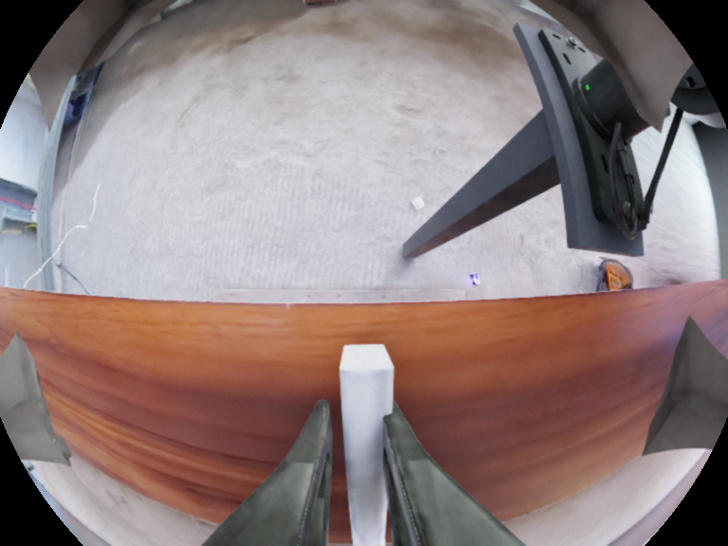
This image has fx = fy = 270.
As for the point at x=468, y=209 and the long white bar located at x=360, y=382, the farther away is the point at x=468, y=209.
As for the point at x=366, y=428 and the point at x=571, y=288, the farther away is the point at x=571, y=288.
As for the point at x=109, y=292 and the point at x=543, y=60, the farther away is the point at x=109, y=292.
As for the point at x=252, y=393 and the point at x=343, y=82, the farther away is the point at x=343, y=82.
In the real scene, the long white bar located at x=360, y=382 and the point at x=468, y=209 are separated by 368 millimeters, point to point.
